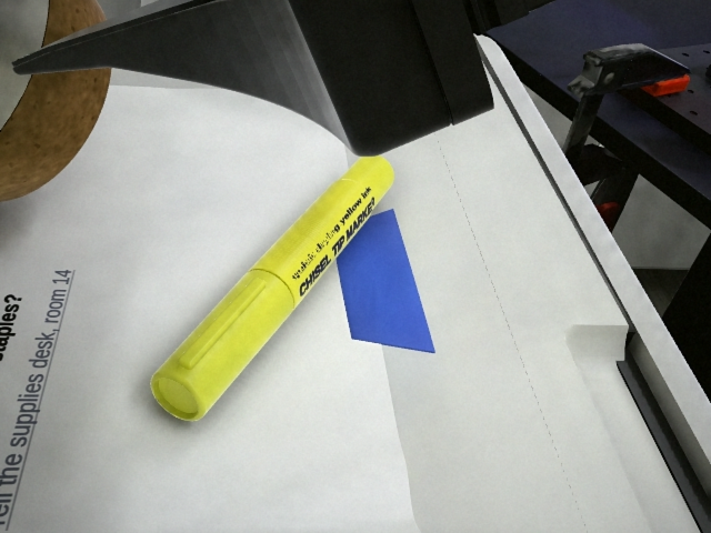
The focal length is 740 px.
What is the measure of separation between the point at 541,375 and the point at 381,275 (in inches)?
2.23

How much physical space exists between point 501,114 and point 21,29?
0.682ft

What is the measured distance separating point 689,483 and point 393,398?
0.276ft

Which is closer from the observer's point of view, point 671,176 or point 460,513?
point 460,513

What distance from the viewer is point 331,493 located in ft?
0.546

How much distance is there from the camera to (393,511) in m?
0.167

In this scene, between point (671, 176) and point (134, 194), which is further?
point (671, 176)

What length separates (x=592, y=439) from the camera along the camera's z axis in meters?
0.194

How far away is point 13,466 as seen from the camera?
16.3 cm

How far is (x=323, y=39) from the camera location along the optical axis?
8.0 centimetres

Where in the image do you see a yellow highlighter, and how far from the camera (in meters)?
(306, 261), 0.206 meters

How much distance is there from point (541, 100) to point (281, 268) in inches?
52.30

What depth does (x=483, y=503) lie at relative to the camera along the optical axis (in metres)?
0.174

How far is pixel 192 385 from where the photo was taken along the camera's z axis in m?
0.167

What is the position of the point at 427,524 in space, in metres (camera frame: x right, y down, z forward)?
(0.016, 0.059, 0.167)

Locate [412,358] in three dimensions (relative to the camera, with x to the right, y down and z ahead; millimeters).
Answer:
(16, 26, 206)

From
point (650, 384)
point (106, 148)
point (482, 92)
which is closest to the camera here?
point (482, 92)

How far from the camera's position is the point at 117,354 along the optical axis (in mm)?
191
